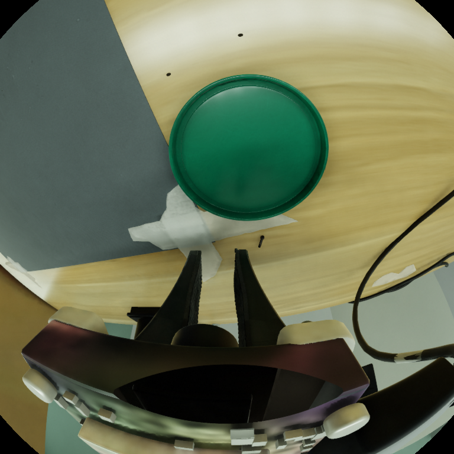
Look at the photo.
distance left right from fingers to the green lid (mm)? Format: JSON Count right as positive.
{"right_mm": 9}
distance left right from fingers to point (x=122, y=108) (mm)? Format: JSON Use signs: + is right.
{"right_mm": -51}
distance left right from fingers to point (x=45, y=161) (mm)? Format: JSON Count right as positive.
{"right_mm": -129}
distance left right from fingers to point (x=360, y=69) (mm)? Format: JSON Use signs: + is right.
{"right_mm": 75}
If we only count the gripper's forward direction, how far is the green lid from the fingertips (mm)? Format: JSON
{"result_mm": 27}
